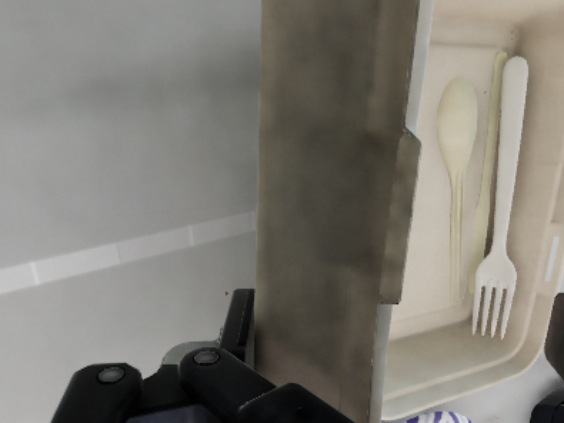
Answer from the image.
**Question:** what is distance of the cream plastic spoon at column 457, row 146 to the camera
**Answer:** 31.5 cm

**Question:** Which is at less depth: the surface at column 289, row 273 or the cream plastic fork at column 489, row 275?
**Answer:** the surface at column 289, row 273

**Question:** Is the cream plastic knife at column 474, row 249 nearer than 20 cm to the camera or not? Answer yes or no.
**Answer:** no

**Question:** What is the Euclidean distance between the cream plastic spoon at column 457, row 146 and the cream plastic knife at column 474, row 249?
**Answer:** 7.9 cm

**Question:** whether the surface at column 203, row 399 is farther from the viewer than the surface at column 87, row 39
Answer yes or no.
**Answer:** no

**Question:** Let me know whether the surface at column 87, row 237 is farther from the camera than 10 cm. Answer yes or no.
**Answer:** yes

